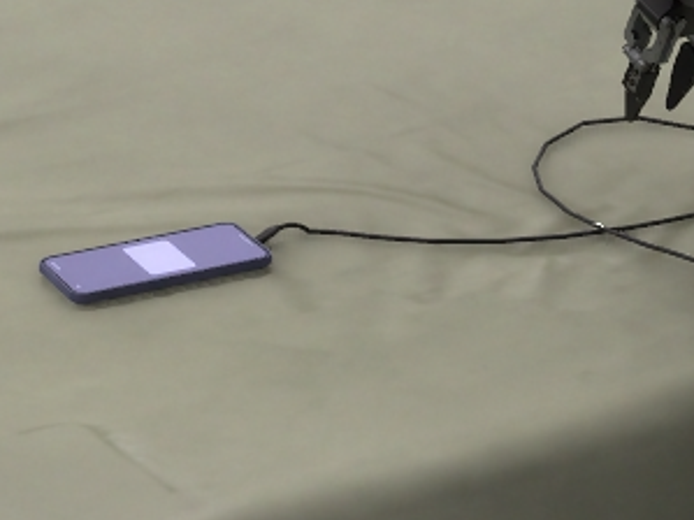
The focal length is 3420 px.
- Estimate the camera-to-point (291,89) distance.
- 301 cm
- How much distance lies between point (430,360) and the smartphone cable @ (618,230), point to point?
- 27 cm
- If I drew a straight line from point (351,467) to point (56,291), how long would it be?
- 38 cm
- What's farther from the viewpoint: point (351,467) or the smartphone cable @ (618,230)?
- the smartphone cable @ (618,230)
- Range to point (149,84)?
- 302 cm
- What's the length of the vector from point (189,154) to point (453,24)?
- 40 cm
